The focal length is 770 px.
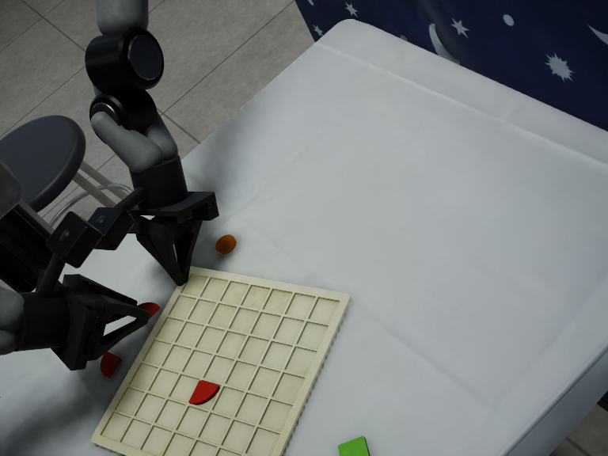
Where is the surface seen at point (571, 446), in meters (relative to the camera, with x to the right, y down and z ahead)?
(0.467, 0.383, 1.347)

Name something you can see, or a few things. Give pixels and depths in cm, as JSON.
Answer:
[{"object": "red quarter-circle tile", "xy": [201, 397], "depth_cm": 77.6}, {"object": "cream grid board", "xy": [195, 335], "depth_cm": 83.7}]

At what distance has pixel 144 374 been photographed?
0.833 meters

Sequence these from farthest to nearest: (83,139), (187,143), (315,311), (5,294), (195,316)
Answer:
(187,143) > (83,139) > (195,316) > (315,311) > (5,294)

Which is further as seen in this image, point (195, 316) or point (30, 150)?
point (30, 150)

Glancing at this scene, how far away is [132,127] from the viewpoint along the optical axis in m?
0.814

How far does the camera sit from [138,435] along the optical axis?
786 mm

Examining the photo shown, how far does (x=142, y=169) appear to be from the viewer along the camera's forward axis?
0.814 meters

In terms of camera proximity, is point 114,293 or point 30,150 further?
point 30,150

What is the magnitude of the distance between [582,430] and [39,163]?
49.26 inches

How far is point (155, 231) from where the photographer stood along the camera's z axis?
0.830 m

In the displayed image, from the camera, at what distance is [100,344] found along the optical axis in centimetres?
78.5

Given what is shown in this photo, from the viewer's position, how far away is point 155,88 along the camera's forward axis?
2.614 m

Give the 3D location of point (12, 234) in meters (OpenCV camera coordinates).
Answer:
(-0.439, 0.010, 1.160)

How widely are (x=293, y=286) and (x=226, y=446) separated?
180mm

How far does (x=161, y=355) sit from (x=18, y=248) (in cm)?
43.8

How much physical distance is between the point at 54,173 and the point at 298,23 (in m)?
1.110

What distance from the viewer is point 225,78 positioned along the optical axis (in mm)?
2477
